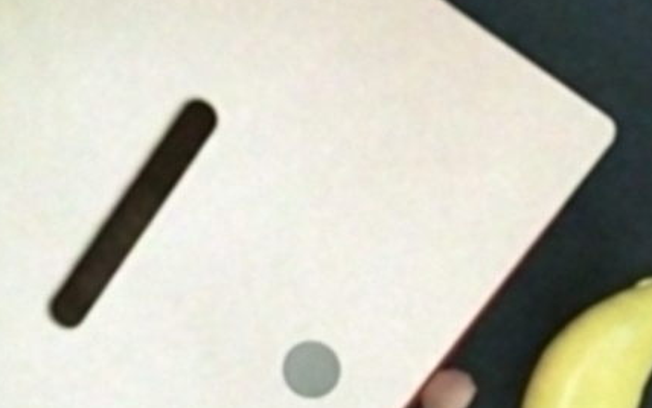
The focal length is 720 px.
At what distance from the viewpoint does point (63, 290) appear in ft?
0.799

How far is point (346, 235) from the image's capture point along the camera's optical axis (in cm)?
15.7

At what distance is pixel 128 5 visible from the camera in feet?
0.547

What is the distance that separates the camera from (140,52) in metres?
0.166

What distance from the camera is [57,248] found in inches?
6.57

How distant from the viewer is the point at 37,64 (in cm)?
16.9

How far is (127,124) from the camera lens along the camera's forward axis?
16.6 centimetres

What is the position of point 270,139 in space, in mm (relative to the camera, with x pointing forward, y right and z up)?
(161, -11, 13)

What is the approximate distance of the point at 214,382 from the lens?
16.0 cm

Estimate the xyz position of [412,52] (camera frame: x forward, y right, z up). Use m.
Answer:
(0.157, 0.019, 0.031)

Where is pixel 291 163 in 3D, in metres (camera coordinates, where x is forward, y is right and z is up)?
(0.160, -0.007, 0.008)

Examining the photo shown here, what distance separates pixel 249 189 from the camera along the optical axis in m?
0.161
